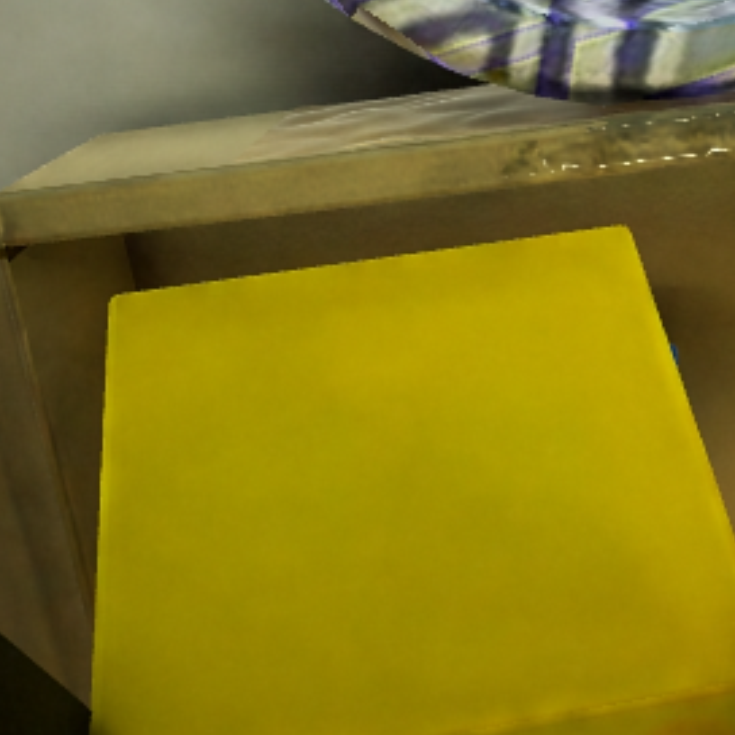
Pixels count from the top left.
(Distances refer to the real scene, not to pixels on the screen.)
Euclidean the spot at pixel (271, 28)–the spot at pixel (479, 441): 18 cm
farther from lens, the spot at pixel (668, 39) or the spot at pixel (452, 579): the spot at pixel (668, 39)
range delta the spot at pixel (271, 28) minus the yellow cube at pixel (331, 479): 17 cm
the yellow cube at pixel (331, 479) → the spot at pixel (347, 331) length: 1 cm
